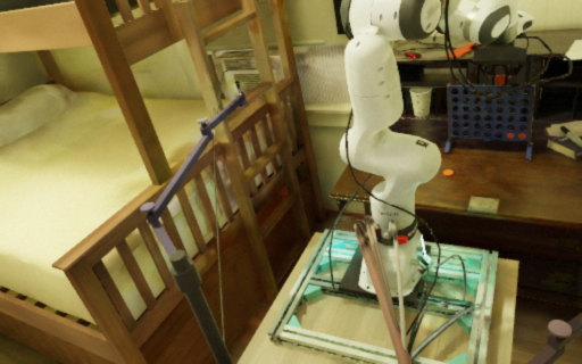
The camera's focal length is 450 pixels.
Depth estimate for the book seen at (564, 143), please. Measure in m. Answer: It's 1.47 m away.
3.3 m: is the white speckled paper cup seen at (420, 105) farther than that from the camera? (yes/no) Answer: no
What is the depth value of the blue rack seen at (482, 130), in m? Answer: Depth: 1.53 m.
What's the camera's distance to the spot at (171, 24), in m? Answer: Approximately 1.54 m.
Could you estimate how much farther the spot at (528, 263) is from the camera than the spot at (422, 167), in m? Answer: It's 0.76 m deeper.
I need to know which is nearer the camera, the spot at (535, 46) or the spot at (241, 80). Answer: the spot at (535, 46)
